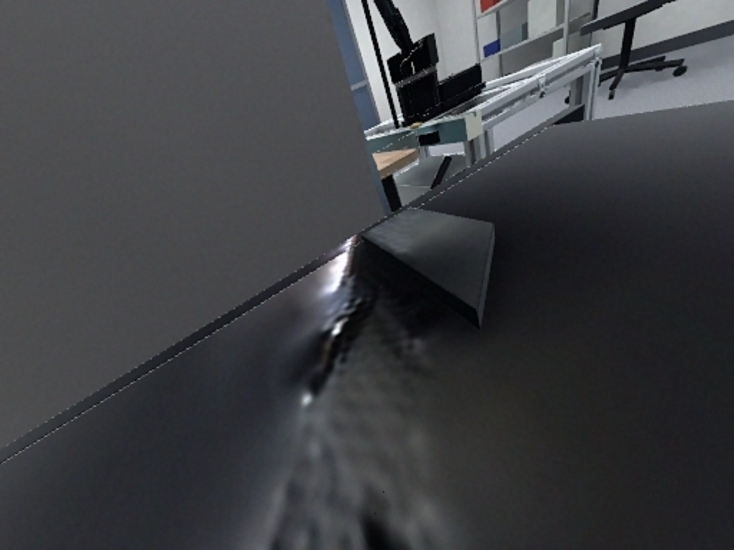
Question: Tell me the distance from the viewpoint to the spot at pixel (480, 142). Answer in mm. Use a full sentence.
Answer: The spot at pixel (480, 142) is at a depth of 450mm.

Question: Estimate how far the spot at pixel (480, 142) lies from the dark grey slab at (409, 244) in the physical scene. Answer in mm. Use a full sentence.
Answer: From the dark grey slab at (409, 244) to the spot at pixel (480, 142) it is 465mm.

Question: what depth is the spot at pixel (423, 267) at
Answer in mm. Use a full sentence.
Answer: The spot at pixel (423, 267) has a depth from the camera of 80mm.

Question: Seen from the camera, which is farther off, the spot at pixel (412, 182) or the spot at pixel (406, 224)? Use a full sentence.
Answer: Between the spot at pixel (412, 182) and the spot at pixel (406, 224), the greater distance from the camera belongs to the spot at pixel (412, 182).

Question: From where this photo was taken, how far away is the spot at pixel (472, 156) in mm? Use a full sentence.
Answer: The spot at pixel (472, 156) is at a depth of 487mm.

